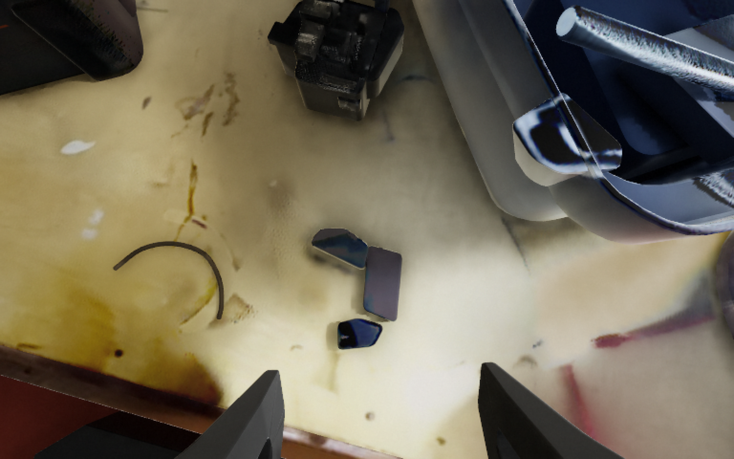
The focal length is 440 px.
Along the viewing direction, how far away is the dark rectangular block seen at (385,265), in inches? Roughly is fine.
Its depth is about 9 inches.
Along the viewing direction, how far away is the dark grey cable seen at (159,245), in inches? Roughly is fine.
Its depth is about 9 inches.
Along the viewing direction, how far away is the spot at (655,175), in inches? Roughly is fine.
Its depth is about 9 inches.
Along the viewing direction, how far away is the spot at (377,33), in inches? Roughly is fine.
Its depth is about 9 inches.
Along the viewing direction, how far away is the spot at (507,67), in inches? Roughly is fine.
Its depth is about 5 inches.
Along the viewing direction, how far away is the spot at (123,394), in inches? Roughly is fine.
Its depth is about 9 inches.
